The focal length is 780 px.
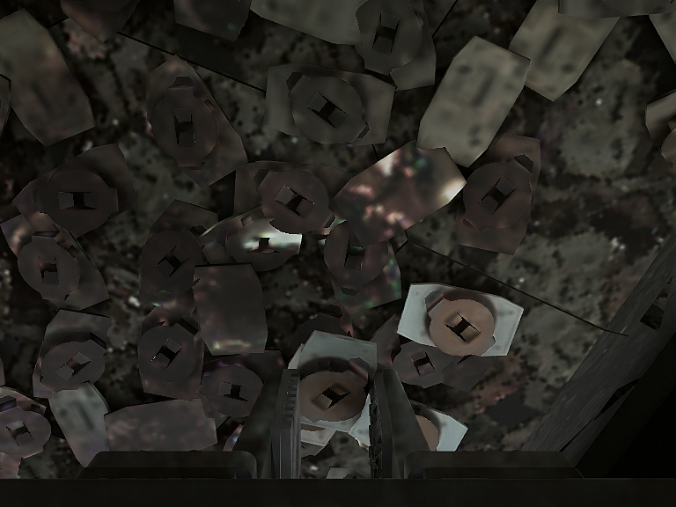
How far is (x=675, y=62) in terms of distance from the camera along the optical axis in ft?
0.605

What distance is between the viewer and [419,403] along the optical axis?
0.717ft

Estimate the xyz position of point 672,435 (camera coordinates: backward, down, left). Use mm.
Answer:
(-379, 88, -163)

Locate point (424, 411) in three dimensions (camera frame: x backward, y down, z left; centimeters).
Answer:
(-21.8, 4.4, -2.4)

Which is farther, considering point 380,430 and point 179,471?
point 380,430

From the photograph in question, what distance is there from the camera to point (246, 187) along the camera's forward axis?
0.649ft

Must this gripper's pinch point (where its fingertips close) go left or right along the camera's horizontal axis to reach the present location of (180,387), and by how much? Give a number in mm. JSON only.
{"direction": "left", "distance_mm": 43}

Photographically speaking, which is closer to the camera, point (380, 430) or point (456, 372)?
point (380, 430)

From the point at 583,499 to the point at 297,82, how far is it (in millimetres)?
117

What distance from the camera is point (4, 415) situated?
0.221 meters

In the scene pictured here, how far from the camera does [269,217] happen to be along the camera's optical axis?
0.197 metres

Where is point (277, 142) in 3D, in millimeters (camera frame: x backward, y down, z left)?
(-196, -28, 15)

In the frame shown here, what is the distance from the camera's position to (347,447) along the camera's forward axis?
23.4 centimetres

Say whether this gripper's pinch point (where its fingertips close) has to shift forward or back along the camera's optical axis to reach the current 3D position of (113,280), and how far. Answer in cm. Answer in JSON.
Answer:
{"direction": "forward", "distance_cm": 2.2}

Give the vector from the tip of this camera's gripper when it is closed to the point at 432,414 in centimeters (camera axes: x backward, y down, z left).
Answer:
(-2.8, 0.5, -2.8)

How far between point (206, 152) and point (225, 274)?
3.3 cm

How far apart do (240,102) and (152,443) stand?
0.103 metres

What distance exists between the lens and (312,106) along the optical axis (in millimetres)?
187

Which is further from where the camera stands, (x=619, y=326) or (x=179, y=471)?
(x=619, y=326)

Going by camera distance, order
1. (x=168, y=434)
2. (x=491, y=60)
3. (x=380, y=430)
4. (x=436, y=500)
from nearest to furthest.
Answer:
1. (x=436, y=500)
2. (x=380, y=430)
3. (x=491, y=60)
4. (x=168, y=434)

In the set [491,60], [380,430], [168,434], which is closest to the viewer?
[380,430]

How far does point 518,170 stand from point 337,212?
0.047 metres

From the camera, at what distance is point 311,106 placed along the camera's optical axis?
0.612 ft

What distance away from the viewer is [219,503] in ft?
0.329

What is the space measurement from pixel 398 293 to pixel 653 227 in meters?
0.069

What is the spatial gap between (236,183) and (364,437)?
0.265ft

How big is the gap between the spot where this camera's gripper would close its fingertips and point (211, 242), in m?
0.054
